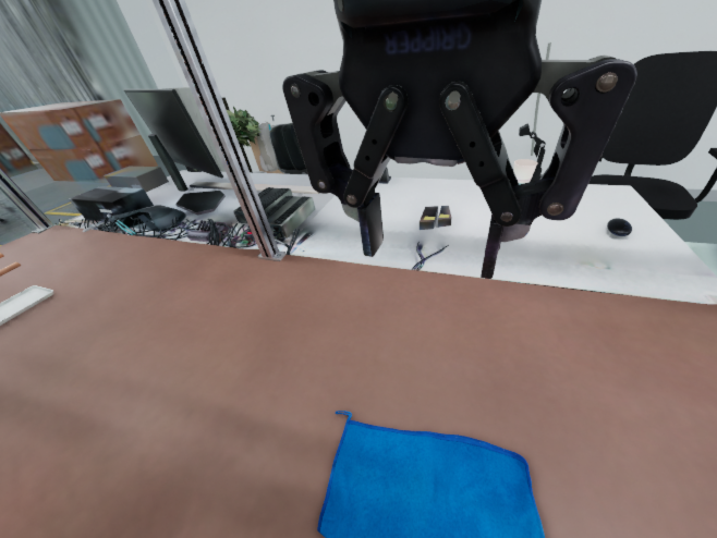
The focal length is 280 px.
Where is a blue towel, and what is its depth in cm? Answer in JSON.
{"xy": [474, 520], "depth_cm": 37.3}
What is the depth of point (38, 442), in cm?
49.9
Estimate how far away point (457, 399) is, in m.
0.50
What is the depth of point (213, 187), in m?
1.46
